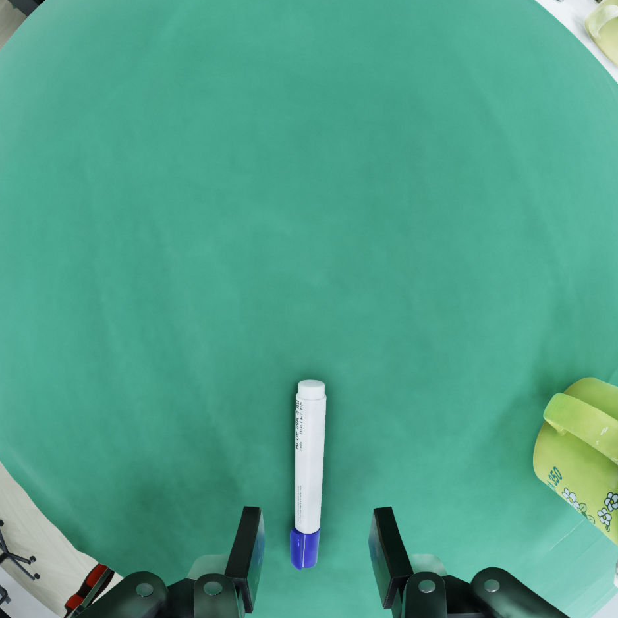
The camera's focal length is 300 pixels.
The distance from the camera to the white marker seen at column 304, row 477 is 0.140 m.
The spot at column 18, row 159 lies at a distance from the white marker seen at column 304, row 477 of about 0.282 m.
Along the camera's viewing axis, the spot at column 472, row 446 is 0.153 m out.
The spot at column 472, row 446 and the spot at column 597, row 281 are 0.144 m apart.
